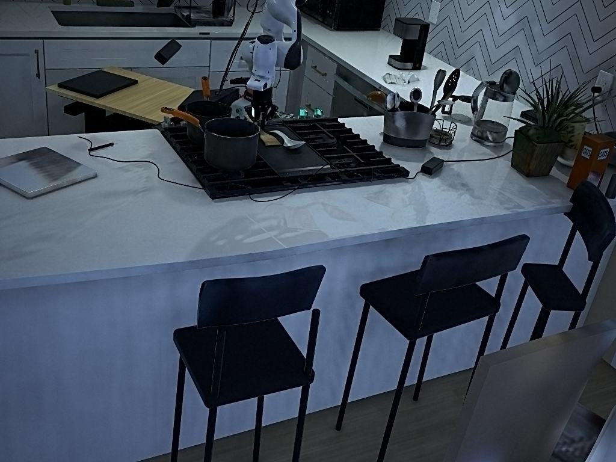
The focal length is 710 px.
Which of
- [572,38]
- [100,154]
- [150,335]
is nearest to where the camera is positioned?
[150,335]

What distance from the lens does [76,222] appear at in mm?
2045

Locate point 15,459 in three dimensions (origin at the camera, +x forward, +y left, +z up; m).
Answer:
(2.215, 0.915, -0.717)

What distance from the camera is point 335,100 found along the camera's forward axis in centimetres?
406.6

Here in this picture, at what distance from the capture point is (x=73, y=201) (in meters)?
2.146

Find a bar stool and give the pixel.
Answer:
[441,278]

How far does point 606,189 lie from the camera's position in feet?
9.055

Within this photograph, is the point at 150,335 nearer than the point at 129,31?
Yes

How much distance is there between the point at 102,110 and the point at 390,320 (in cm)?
212.3

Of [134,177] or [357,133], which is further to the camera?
[357,133]

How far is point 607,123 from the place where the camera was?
3.157 m

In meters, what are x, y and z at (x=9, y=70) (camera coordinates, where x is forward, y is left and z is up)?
(3.689, 1.559, 0.840)

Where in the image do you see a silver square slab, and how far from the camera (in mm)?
(31, 180), 2191 mm

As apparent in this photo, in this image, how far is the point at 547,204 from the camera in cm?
256.3

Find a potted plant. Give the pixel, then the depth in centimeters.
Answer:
(542, 156), 271.8 centimeters

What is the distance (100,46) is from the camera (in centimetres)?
382.4

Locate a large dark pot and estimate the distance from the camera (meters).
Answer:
(241,147), 2.348 meters

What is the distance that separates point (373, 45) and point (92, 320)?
108.56 inches

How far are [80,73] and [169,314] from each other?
2.141 meters

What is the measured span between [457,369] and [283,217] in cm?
131.9

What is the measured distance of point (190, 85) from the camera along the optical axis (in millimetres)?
4167
